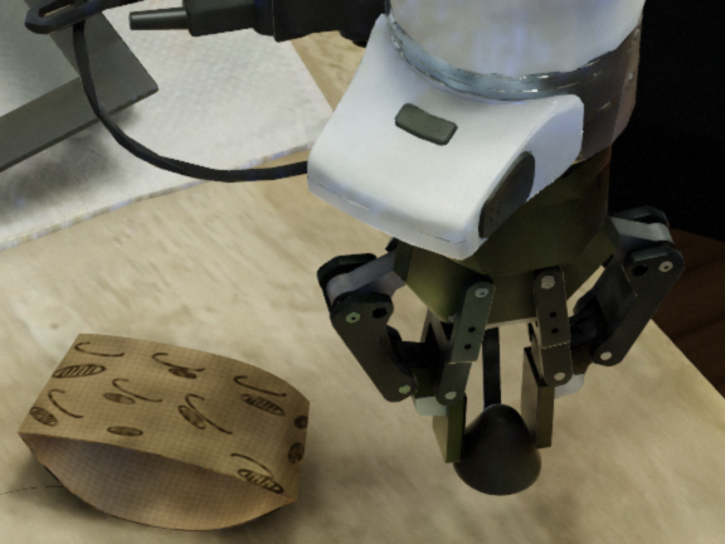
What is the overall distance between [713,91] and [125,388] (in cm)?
124.4

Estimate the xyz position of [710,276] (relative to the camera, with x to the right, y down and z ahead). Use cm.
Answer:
(27.4, 0.3, 286.7)

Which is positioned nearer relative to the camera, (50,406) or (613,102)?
(613,102)

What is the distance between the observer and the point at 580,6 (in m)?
1.20

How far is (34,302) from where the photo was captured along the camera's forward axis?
1.55 m

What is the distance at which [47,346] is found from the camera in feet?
5.04

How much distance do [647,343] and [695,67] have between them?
1.13 metres

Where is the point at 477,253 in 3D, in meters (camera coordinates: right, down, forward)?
(0.040, -0.006, 1.278)

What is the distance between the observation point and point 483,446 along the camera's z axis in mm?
1381

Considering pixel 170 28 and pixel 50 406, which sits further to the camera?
pixel 50 406

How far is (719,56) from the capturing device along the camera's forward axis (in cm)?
267.0

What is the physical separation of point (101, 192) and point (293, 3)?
12.49 inches

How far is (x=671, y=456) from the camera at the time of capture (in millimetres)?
1499

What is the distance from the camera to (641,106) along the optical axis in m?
2.63

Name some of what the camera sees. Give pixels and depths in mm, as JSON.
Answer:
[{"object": "black utensil", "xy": [491, 467], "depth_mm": 1384}, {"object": "brown patterned sleeve", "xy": [227, 452], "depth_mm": 1441}]

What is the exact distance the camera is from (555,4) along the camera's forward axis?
3.902 feet

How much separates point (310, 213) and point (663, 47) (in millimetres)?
1113

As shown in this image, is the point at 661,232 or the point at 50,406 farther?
the point at 50,406
